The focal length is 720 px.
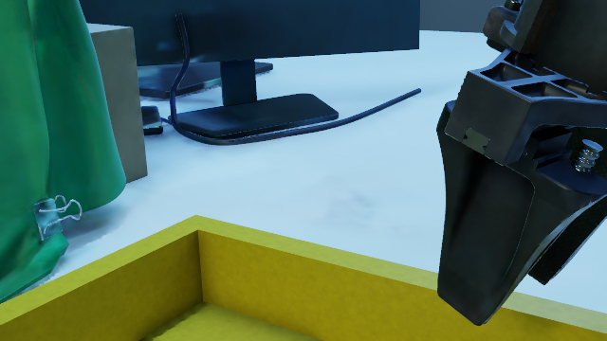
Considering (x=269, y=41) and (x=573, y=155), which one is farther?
(x=269, y=41)

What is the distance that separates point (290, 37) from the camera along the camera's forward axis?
1.129m

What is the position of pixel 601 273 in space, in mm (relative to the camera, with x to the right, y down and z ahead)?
(235, 81, 565)

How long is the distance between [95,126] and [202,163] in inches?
9.88

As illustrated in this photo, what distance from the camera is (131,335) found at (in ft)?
1.541

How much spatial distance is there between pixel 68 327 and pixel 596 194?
32.5cm

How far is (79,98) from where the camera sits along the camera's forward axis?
2.051 feet

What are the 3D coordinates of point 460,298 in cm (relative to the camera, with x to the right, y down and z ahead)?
(5.6, 4.6, 25.5)

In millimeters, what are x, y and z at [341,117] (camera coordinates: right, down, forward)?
(59, -80, 1094)

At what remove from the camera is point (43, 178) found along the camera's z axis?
1.928 ft

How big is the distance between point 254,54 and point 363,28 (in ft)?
0.596

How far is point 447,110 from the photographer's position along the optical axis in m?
0.226

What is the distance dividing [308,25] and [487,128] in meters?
0.966

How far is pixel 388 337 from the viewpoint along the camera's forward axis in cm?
44.0

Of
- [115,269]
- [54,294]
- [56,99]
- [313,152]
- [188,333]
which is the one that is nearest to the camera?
[54,294]

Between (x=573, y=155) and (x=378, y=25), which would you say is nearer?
(x=573, y=155)

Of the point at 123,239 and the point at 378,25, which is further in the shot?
the point at 378,25

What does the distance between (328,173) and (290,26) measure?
0.378 m

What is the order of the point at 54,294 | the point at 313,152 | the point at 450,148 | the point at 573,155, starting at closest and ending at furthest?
the point at 450,148
the point at 573,155
the point at 54,294
the point at 313,152

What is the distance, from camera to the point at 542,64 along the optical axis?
0.732 feet

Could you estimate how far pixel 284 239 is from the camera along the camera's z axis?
48.9 centimetres

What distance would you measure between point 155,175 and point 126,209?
0.371ft

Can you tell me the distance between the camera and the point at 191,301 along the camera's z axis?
20.29 inches
